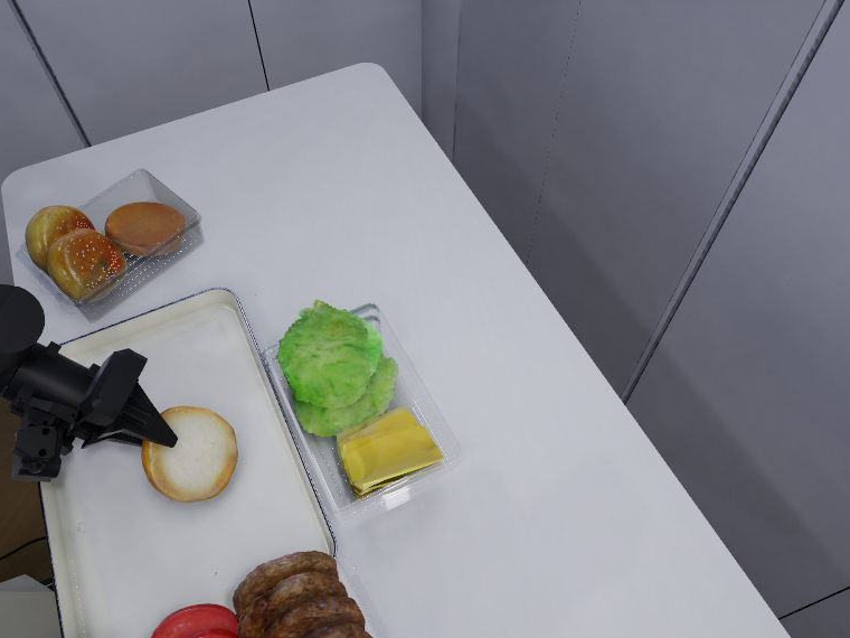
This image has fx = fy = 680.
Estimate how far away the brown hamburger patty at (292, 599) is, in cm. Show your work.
True size ≈ 9.0 cm
Edge pixels: (237, 629), (336, 577)
Size in the image = sqrt((336 - 237)^2 + (629 - 577)^2) = 112 px
Distance from the camera = focal length * true size / size in the image = 680 * 9.0 / 112 = 54.6 cm
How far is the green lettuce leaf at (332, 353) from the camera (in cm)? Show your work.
True size ≈ 10.0 cm
Edge pixels: (296, 390), (363, 323)
Size in the image = sqrt((363 - 296)^2 + (390 - 323)^2) = 95 px
Distance from the camera = focal length * true size / size in the image = 680 * 10.0 / 95 = 71.6 cm
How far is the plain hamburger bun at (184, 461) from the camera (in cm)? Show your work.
True size ≈ 9.5 cm
Edge pixels: (167, 497), (211, 411)
Size in the image = sqrt((211 - 167)^2 + (497 - 411)^2) = 97 px
Distance from the camera = focal length * true size / size in the image = 680 * 9.5 / 97 = 66.6 cm
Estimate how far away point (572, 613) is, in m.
0.613
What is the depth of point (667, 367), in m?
1.074
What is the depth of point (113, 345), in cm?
80.6
